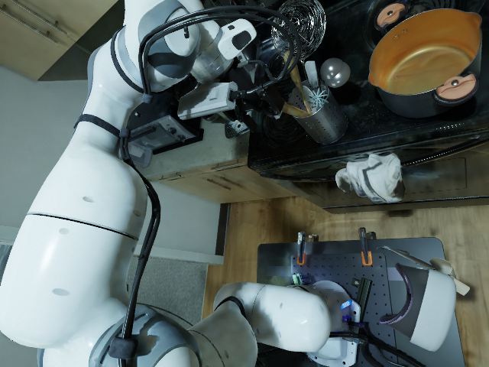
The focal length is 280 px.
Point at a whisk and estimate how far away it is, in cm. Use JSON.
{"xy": [315, 97], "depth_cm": 69.2}
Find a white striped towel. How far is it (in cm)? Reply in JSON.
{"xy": [381, 180], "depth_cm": 80.7}
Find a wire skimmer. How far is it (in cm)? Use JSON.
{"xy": [282, 8], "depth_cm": 72.5}
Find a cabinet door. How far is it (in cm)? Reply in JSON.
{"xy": [190, 183], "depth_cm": 175.3}
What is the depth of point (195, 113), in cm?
48.0
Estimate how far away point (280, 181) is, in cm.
119.5
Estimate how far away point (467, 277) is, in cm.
128.2
